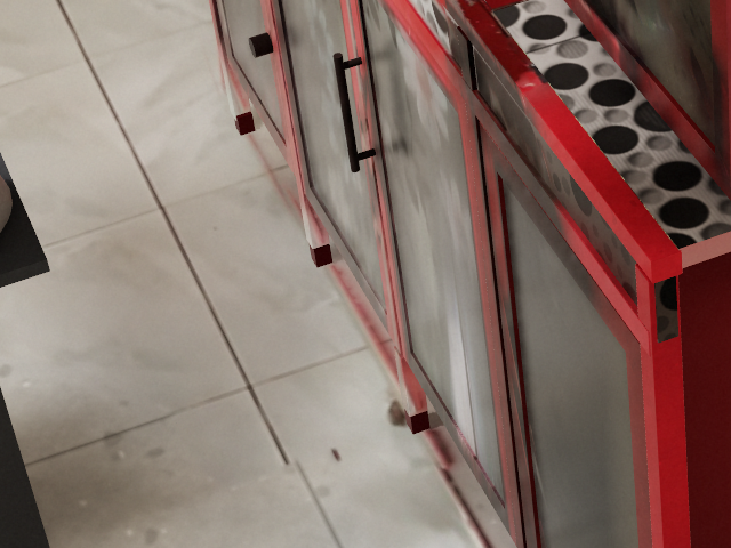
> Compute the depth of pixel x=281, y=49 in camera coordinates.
283 cm
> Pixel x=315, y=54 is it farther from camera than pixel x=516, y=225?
yes
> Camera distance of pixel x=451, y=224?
231 cm
